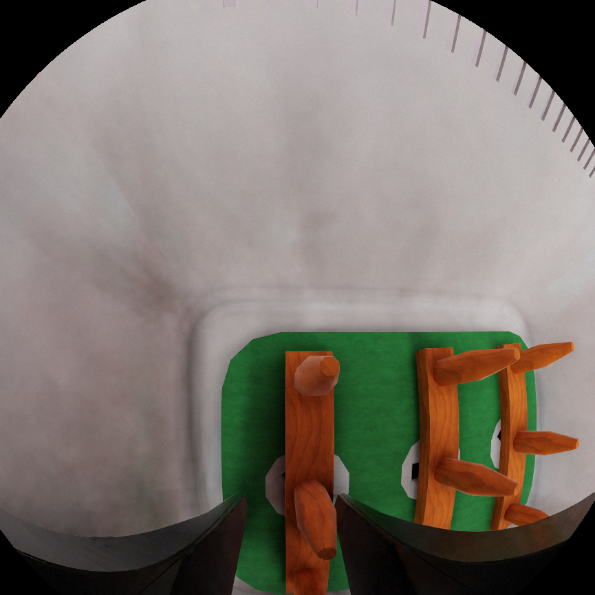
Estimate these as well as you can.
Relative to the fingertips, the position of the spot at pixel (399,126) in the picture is higher.
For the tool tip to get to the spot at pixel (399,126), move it 4 centimeters to the right, 14 centimeters up and 1 centimeter forward.
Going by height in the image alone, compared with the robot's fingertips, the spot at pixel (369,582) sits lower.
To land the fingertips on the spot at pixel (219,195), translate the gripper 3 centimeters to the left, 12 centimeters up and 3 centimeters forward.
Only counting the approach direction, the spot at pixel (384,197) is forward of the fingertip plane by 3 centimeters.
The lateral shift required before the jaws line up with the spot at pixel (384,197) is 4 centimeters to the right.
